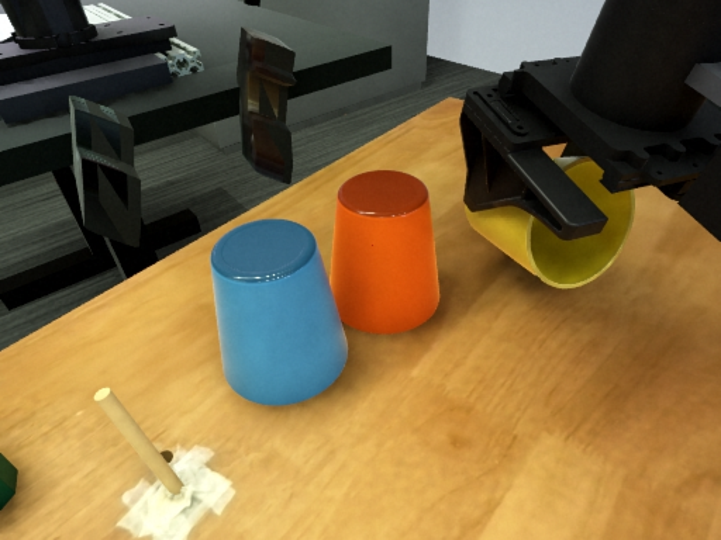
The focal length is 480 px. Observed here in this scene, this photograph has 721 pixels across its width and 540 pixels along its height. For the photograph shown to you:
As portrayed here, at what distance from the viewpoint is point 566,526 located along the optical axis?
213 mm

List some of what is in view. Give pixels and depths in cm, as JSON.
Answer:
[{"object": "blue cup", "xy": [269, 333], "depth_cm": 23.9}, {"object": "orange cup", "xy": [396, 265], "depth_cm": 27.8}]

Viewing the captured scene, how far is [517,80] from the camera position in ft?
0.783

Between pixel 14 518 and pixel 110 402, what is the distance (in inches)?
3.75

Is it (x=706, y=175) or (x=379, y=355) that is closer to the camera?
(x=706, y=175)

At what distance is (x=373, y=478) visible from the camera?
23.4cm

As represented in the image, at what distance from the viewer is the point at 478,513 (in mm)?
219

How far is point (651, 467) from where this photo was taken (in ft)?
0.763

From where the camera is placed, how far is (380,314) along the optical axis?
0.972ft

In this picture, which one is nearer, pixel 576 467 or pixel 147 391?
pixel 576 467

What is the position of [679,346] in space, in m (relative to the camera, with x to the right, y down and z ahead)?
(0.194, 0.047, 0.290)

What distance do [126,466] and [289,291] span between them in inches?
4.92

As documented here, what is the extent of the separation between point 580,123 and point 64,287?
1.546 meters

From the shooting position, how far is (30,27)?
15.76 inches

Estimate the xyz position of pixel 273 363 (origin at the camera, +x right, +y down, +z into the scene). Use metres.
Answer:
(-0.045, 0.049, 0.250)

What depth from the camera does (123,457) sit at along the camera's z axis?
0.247m

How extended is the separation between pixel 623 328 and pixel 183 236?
148.4 centimetres

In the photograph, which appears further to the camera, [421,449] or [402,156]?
[402,156]
